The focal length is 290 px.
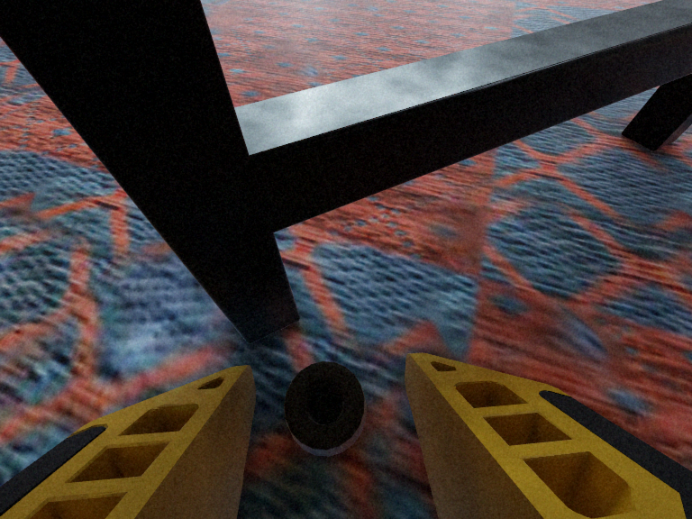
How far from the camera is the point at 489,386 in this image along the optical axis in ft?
0.228

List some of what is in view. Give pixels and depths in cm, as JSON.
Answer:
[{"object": "small black hollow cylinder", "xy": [308, 405], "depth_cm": 8.9}]

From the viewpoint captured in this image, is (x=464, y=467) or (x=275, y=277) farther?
(x=275, y=277)

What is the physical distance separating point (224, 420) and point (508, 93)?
0.105 metres

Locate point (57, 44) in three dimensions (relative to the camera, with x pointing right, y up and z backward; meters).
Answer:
(-0.032, 0.024, -0.033)

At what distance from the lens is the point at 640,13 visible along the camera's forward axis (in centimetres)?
9.9

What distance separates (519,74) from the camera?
0.240 feet

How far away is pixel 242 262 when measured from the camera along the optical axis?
73mm

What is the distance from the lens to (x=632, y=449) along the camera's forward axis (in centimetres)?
4.6

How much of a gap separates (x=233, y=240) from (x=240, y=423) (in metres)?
0.049

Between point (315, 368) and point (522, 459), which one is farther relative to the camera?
point (315, 368)

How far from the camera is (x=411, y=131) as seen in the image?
0.222 ft

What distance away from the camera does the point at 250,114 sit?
6.3 cm

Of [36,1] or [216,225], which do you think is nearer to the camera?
[36,1]

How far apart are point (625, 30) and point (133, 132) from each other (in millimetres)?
136

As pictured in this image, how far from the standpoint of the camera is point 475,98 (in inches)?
2.75

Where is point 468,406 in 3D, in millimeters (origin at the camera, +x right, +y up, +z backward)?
(25, -30, -59)
